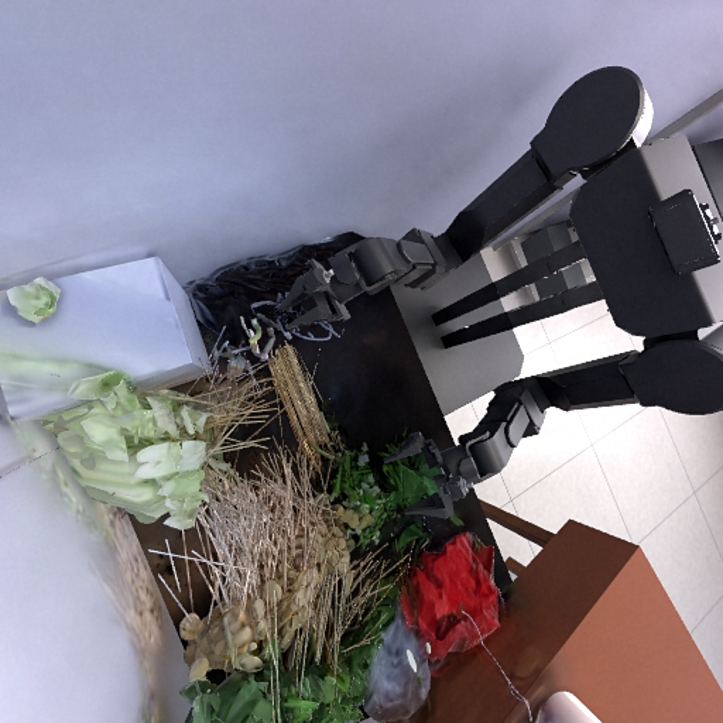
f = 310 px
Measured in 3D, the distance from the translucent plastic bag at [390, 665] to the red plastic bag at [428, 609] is 0.148 metres.
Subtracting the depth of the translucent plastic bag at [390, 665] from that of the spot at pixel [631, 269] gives -0.245 metres.
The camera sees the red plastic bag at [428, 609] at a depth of 0.734 metres.
